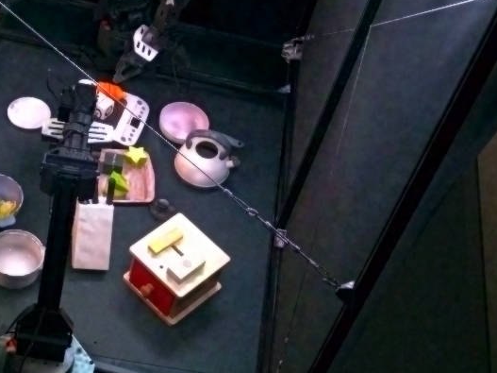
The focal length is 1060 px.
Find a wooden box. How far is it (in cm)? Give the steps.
Position in the image: (177, 305)
Opposite edges: (143, 300), (207, 236)
Size in the image = sqrt((207 - 143)^2 + (300 - 236)^2) = 91 px
Physical size ≈ 18.5 cm
Depth = focal length * physical size / size in the image = 1060 * 18.5 / 91 = 215.5 cm
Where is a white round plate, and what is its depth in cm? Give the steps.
Position in the image: (23, 107)
Opposite edges: (7, 113), (50, 113)
Size in the image = 50 - 7 = 43 px
Physical size ≈ 10.0 cm
Depth = focal length * physical size / size in the image = 1060 * 10.0 / 43 = 246.5 cm
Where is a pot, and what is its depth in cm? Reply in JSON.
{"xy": [19, 265], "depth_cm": 217.7}
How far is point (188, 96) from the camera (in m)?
2.56
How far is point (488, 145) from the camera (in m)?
3.41
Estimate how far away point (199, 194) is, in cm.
236.7
